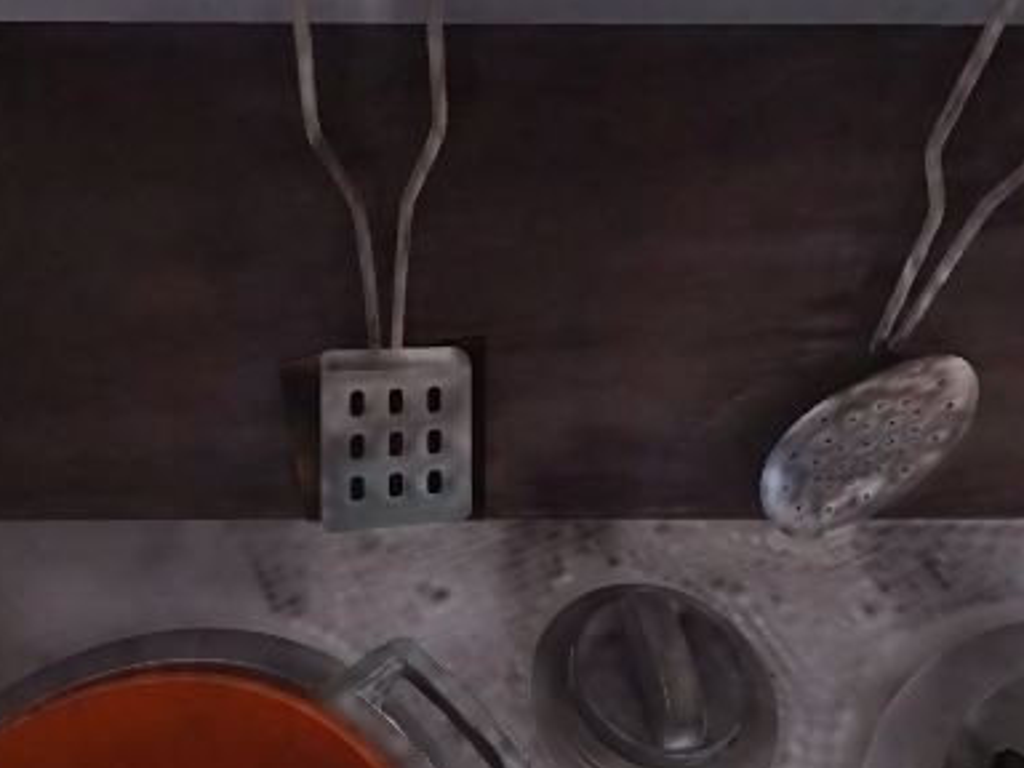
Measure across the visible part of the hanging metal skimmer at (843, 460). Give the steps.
Real size ≈ 5.3 cm
Edges: (765, 513), (975, 373)
Apparent size = √((975 − 765)² + (513 − 373)²) = 252 px
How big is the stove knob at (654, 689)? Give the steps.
Real size ≈ 3.8 cm
Edges: (620, 757), (695, 608)
Apparent size = √((695 − 620)² + (757 − 608)²) = 167 px
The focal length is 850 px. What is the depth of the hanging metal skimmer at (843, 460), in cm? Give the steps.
Depth = focal length × real size ÷ apparent size = 850 × 5.3 ÷ 252 = 17.9 cm
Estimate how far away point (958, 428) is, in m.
0.19
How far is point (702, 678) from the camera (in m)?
0.18
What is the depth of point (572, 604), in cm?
20.5
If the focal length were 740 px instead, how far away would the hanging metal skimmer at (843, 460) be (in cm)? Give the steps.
Depth = focal length × real size ÷ apparent size = 740 × 5.3 ÷ 252 = 15.6 cm
